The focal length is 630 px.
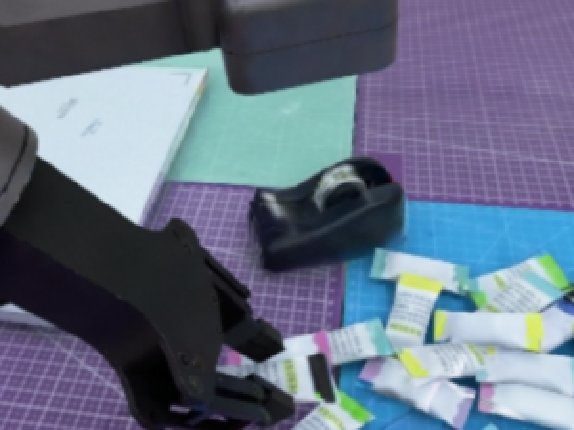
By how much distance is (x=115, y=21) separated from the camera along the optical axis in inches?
5.60

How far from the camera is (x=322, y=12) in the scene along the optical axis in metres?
0.142

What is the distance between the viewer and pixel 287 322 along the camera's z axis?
0.384 m

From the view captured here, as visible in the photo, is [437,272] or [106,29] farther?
[437,272]

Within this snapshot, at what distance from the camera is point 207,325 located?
0.232m

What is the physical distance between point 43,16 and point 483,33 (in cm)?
60.5

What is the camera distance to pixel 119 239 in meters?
0.217

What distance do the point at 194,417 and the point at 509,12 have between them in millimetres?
631

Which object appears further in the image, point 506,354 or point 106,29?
point 506,354

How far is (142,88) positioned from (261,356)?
0.346m

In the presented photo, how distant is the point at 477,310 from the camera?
381 millimetres

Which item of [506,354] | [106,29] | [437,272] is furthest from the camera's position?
[437,272]

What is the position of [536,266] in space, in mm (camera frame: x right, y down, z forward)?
(154, 34, 402)

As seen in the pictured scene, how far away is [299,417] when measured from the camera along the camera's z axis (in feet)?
1.095

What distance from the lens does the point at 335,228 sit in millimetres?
403

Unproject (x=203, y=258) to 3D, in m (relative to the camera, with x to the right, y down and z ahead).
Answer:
(-0.036, 0.019, 0.261)

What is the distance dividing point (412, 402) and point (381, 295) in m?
0.083
